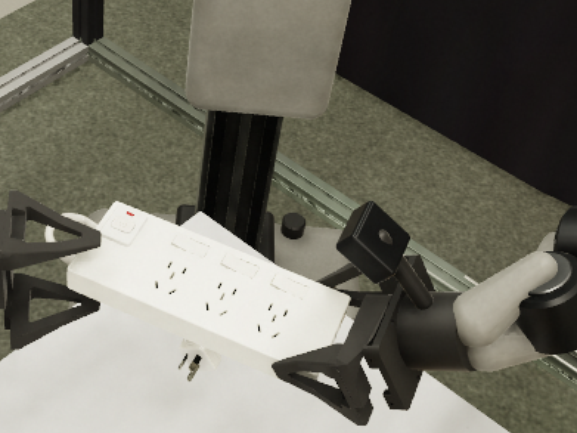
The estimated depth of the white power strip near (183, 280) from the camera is 83 centimeters.
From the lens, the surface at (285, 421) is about 104 centimeters away.
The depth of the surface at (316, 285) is 85 centimeters.
